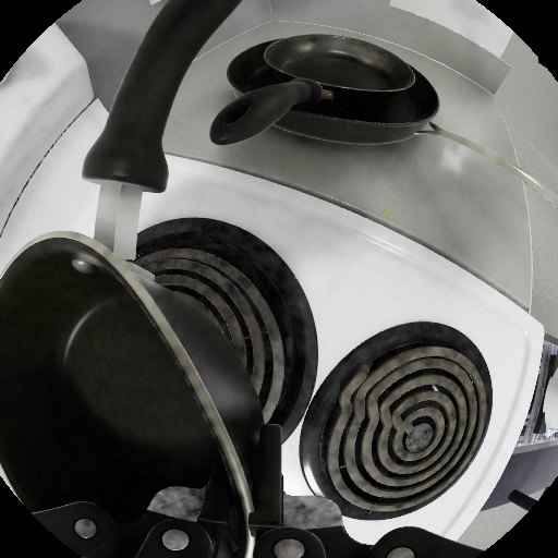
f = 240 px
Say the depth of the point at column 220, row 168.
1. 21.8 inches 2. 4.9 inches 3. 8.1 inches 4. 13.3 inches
3

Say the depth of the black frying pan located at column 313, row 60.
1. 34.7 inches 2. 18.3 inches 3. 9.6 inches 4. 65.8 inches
3

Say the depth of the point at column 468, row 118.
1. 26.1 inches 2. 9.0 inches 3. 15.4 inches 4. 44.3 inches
2

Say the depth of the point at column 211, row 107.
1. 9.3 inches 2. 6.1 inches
1

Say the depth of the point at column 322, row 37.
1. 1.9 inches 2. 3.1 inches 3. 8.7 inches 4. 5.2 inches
3

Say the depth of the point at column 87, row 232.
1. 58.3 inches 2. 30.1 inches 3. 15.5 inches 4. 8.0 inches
4

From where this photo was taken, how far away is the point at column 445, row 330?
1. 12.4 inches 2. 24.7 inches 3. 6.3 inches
3

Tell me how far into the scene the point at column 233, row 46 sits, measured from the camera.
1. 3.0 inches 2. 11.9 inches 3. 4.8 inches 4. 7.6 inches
2

